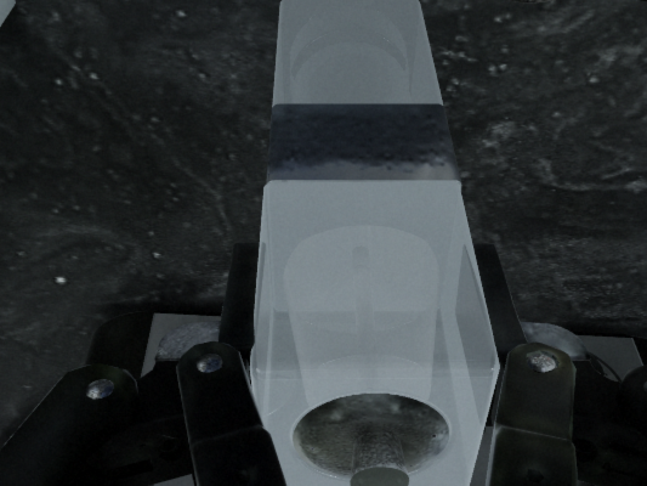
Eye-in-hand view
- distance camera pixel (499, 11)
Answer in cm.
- The camera is 25.0 centimetres from pixel (499, 11).
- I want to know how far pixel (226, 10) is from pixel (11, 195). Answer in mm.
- Roughly 124 millimetres in a straight line.
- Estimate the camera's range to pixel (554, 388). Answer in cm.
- Estimated at 12.6 centimetres.
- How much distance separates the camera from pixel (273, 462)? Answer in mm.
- 107 millimetres, roughly.
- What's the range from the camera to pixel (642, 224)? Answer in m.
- Depth: 0.317 metres.
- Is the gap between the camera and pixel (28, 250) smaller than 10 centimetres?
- Nope.
